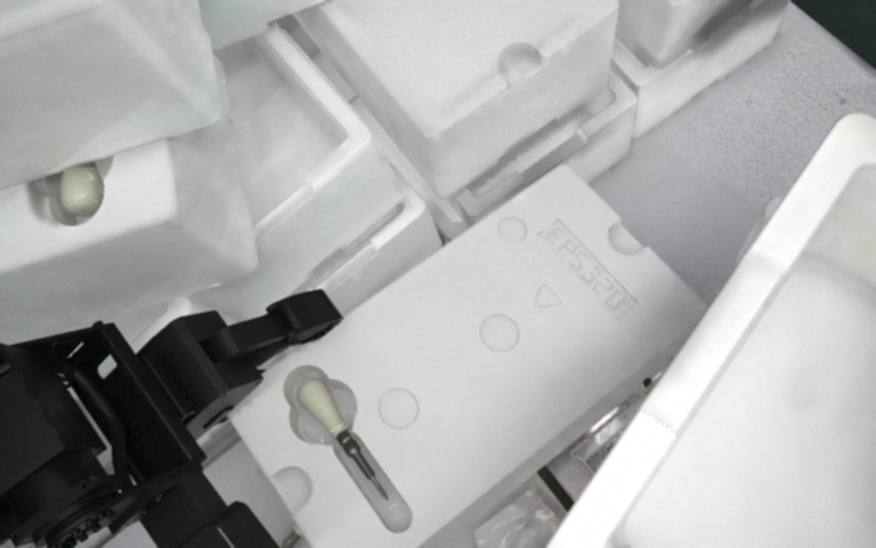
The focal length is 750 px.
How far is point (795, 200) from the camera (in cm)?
22.8
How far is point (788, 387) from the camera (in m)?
0.292
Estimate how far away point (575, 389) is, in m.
0.534
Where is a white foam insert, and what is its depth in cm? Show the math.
Pixel: (469, 328)
Edge pixels: (286, 506), (652, 250)
Size in pixels = sqrt((652 - 286)^2 + (506 - 250)^2) = 447 px
Physical size: about 32.7 cm
Distance from the camera = focal length * physical size / size in pixels = 750 * 32.7 / 447 = 54.9 cm
